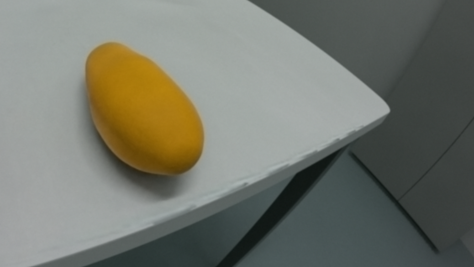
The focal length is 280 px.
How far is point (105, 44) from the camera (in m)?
0.202
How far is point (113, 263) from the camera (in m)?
0.802
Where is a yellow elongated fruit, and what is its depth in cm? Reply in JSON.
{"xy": [128, 93], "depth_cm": 14.4}
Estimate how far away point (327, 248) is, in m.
1.064
